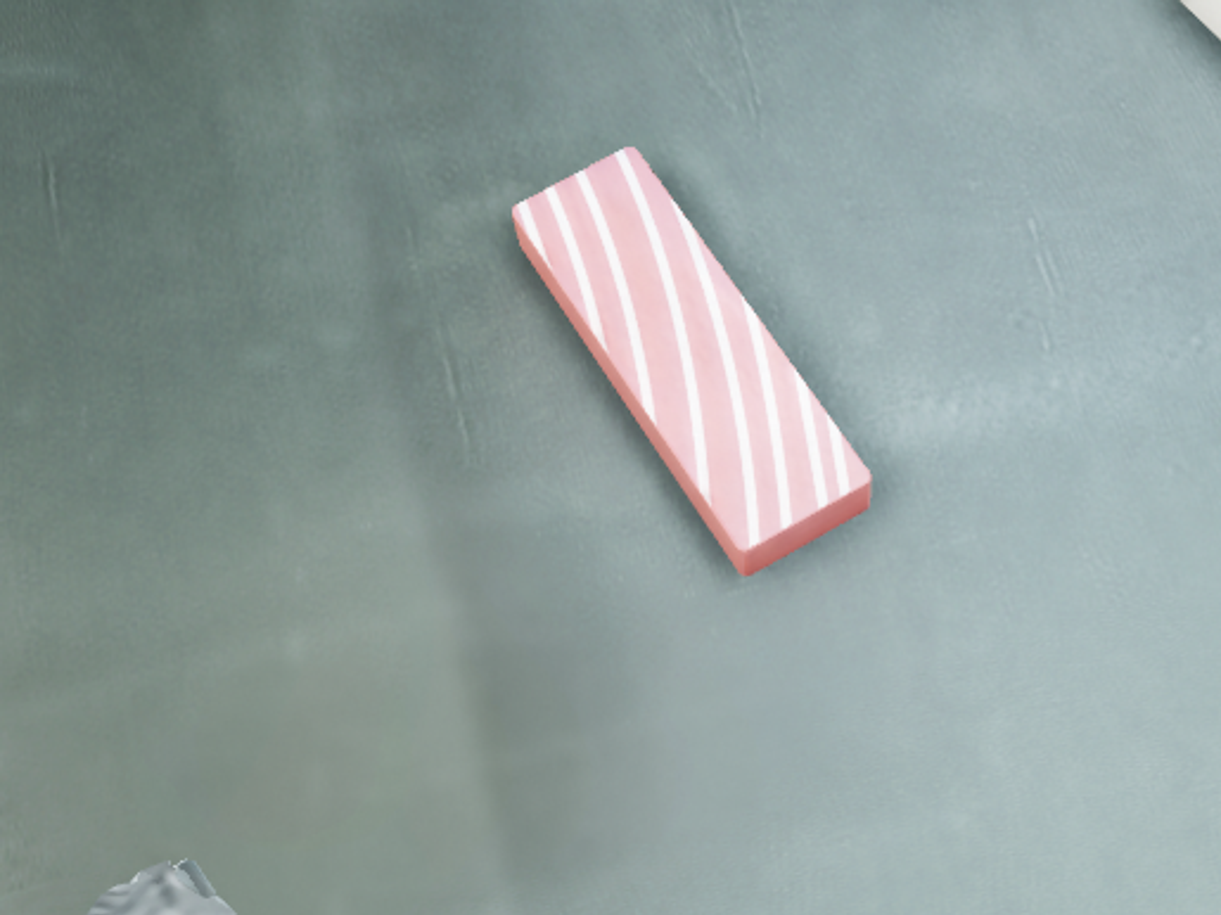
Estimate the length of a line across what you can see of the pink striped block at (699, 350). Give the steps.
Actual size ≈ 2.6 cm
Edge pixels: (624, 402), (756, 313)
Size in the image = √((756 - 624)² + (402 - 313)²) = 159 px
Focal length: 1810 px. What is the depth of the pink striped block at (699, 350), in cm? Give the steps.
Distance from the camera = focal length · actual size / size in the image = 1810 · 2.6 / 159 = 29.6 cm
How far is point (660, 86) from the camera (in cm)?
32.7
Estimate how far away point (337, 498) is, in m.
0.30
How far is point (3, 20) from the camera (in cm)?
33.3
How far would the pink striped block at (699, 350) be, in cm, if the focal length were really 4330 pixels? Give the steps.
Distance from the camera = focal length · actual size / size in the image = 4330 · 2.6 / 159 = 70.8 cm
